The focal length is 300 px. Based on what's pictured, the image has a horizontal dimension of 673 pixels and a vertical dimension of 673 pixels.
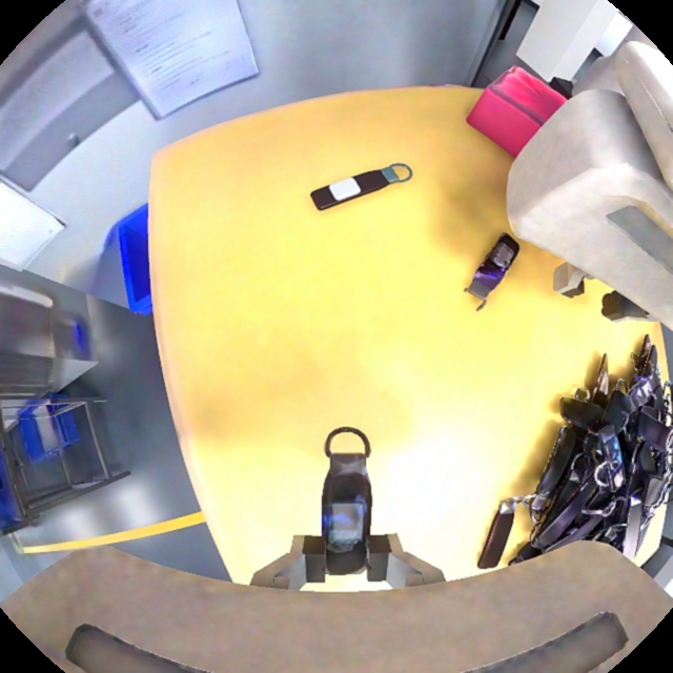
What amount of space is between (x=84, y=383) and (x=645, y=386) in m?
2.18

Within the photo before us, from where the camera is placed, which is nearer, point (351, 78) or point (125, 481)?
point (351, 78)

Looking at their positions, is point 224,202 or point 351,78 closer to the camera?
point 224,202

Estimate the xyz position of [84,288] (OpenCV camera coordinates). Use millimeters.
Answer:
(-900, -171, 787)

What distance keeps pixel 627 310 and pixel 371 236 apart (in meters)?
0.20

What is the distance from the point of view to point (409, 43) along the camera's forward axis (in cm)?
43.6

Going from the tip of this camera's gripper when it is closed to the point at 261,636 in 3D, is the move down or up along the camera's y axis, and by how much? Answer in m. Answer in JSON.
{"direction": "up", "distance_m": 0.022}

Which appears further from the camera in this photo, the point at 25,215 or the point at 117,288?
the point at 117,288

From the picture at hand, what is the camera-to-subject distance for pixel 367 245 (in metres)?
0.22

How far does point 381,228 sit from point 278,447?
18.0cm

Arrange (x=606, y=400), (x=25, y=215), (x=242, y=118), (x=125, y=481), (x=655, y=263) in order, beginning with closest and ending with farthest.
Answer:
(x=655, y=263) → (x=606, y=400) → (x=242, y=118) → (x=25, y=215) → (x=125, y=481)

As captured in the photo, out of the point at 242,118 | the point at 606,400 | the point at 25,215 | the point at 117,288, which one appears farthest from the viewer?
the point at 117,288

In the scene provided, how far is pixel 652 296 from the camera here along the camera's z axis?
0.292ft

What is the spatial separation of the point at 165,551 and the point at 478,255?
2001 millimetres

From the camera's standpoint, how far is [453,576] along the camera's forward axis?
18.2 centimetres

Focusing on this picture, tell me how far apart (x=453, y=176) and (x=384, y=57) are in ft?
1.85

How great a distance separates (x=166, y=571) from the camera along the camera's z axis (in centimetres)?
6.5

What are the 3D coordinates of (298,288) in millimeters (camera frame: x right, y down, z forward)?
(-28, -35, 213)

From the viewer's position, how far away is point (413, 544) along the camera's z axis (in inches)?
7.40

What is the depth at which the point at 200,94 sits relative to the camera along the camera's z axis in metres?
0.41

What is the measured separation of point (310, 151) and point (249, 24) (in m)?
0.42

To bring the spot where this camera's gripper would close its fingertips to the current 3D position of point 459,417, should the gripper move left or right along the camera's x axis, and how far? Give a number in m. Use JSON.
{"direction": "right", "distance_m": 0.085}

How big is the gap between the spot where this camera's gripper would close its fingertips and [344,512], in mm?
23

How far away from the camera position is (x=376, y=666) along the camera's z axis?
1.48 inches

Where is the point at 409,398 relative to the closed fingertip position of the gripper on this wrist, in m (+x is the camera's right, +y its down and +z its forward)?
(0.047, -0.055, 0.086)

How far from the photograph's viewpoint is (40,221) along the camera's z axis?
0.44m

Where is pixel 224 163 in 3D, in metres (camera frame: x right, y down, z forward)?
(-0.104, -0.160, 0.230)
